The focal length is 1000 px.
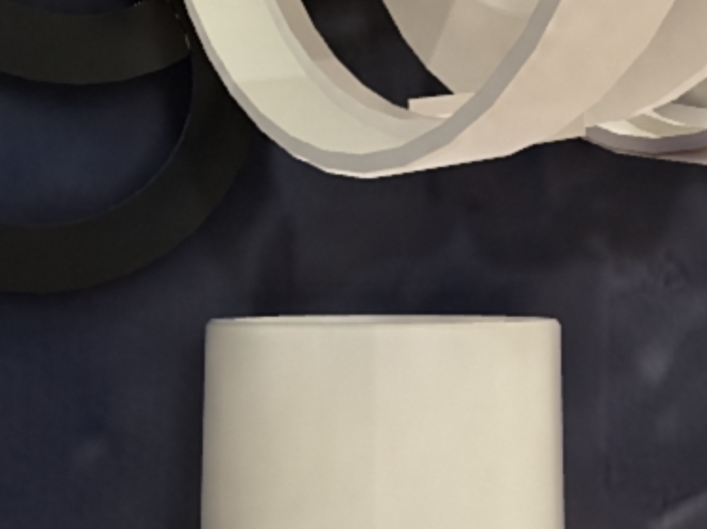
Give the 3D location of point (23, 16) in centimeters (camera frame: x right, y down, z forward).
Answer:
(-4.8, -3.7, 14.7)

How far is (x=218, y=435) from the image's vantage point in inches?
5.38

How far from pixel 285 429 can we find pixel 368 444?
0.01m

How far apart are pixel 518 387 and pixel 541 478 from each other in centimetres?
1.3

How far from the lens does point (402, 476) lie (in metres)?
0.12

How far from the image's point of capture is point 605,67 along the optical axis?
0.09 metres

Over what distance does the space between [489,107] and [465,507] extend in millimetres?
59

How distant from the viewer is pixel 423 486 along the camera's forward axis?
124 millimetres

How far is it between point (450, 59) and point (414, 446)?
0.05 meters

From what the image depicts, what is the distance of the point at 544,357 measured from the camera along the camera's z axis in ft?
0.45

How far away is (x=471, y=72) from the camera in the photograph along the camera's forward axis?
0.434 ft

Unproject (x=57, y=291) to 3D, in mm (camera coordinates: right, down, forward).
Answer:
(-45, 4, 158)

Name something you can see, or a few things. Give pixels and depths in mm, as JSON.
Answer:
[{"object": "stacked rubber ring", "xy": [133, 29], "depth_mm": 152}]

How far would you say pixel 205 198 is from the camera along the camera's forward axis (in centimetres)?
16.1

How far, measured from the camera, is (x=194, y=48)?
0.503ft
